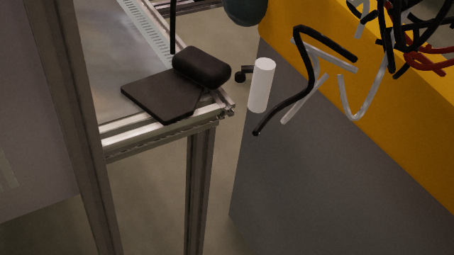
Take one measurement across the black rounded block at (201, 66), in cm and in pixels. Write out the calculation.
Actual span ≈ 5.9 cm
Opposite edges: (193, 81), (209, 53)
Span in pixels = √((209 - 193)² + (81 - 53)²) = 32 px
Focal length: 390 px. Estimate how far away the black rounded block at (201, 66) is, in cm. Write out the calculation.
Distance = focal length · actual span / span in pixels = 390 · 5.9 / 32 = 71.9 cm
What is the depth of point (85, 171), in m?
0.520
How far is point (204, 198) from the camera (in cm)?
87.2
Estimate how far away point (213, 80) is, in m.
0.663
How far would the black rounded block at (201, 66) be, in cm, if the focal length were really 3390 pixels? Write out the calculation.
Distance = focal length · actual span / span in pixels = 3390 · 5.9 / 32 = 625.0 cm
